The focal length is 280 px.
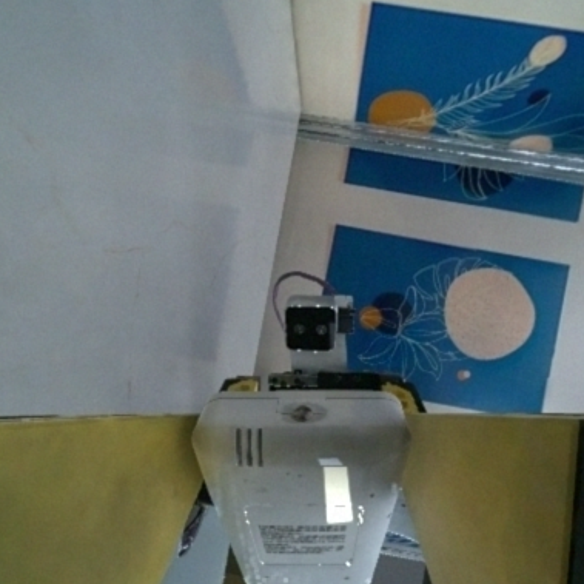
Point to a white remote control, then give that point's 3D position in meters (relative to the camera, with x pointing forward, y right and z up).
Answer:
(275, 464), at (0.060, -0.003, -0.041)

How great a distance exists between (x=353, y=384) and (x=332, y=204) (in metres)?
0.630

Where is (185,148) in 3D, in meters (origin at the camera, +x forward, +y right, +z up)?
(0.275, -0.089, 0.120)

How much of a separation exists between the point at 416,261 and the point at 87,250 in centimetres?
70.5

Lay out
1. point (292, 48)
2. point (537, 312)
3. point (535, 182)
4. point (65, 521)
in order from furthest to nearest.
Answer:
point (535, 182) > point (537, 312) > point (292, 48) > point (65, 521)

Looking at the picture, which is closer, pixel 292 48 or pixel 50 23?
pixel 50 23

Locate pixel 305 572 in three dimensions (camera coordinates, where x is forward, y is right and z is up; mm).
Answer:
(86, 6, -102)

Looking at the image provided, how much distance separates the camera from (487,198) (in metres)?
0.723

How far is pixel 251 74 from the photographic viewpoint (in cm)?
40.7

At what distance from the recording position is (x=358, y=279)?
73.0cm

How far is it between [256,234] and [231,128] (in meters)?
0.181

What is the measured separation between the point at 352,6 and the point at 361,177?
312 millimetres

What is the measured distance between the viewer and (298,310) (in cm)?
21.6

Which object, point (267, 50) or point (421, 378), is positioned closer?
point (267, 50)

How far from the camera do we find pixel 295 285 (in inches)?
29.46

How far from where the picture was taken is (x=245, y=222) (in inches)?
17.97

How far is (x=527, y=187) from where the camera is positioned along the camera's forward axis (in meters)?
0.715

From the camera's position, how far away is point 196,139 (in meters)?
0.291
